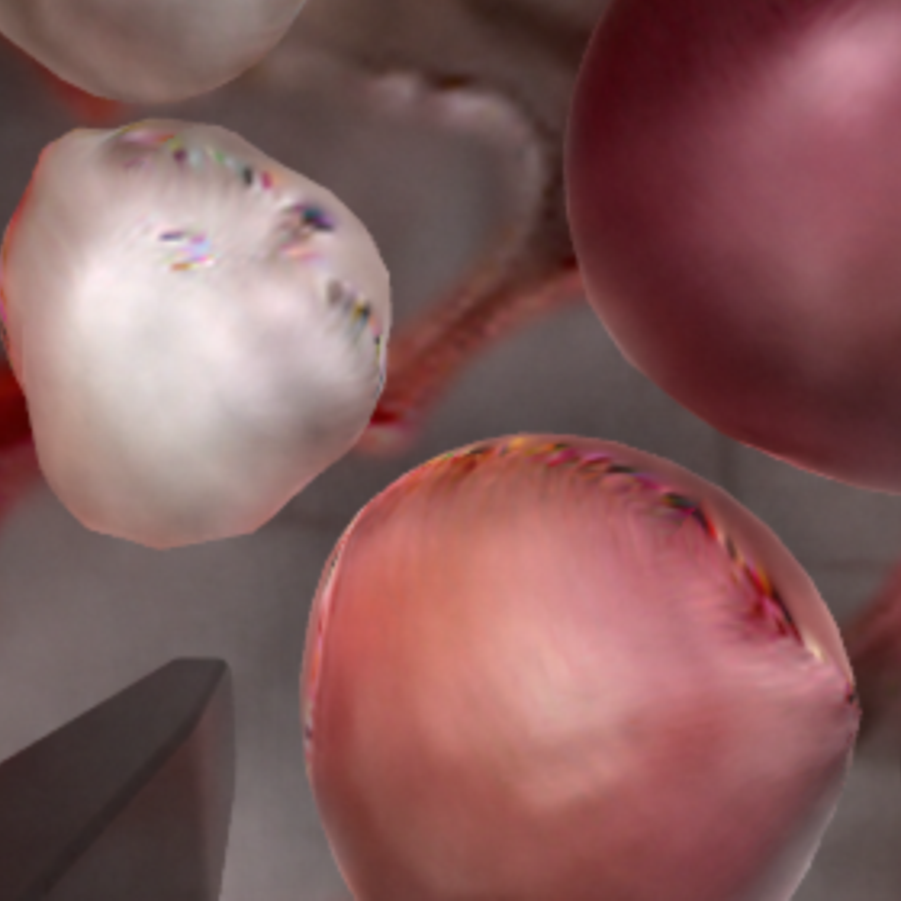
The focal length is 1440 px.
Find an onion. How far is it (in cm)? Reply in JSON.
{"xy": [526, 616], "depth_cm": 9.1}
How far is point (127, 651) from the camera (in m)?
0.130
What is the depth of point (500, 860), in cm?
9.0
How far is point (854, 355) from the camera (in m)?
0.081
